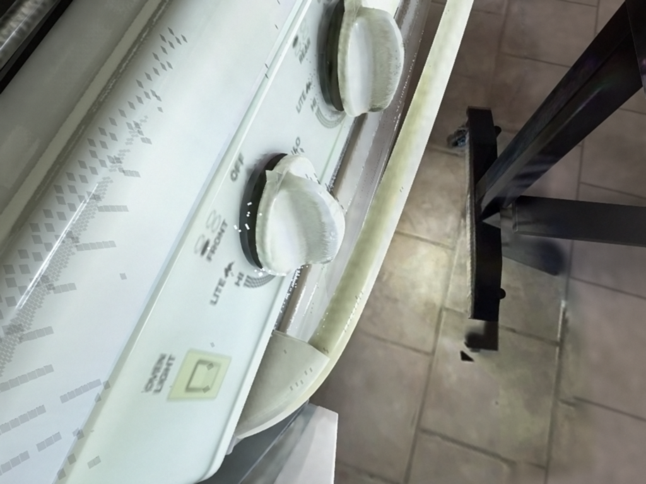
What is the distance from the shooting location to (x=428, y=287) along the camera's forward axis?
987 mm

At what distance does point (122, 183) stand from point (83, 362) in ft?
0.146

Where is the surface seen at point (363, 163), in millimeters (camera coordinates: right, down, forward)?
(43, -84, 384)

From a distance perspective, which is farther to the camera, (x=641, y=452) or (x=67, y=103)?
(x=641, y=452)

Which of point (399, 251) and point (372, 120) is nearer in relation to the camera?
point (372, 120)

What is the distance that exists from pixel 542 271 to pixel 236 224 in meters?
1.072

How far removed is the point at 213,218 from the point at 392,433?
0.916 m

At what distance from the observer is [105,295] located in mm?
89

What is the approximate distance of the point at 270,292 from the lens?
0.172m

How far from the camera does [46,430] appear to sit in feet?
0.270

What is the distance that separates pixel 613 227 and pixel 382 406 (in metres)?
0.728

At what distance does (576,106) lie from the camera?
1.830ft

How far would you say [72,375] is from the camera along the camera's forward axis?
8.5 cm

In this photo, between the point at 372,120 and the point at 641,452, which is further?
the point at 641,452

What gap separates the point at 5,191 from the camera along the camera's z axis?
0.089m

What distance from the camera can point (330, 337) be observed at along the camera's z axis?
19.7 cm

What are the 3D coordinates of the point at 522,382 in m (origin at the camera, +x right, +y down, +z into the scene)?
(0.501, 0.355, 0.901)

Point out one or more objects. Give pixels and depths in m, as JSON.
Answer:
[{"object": "burner knob", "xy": [306, 227], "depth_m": 0.144}]
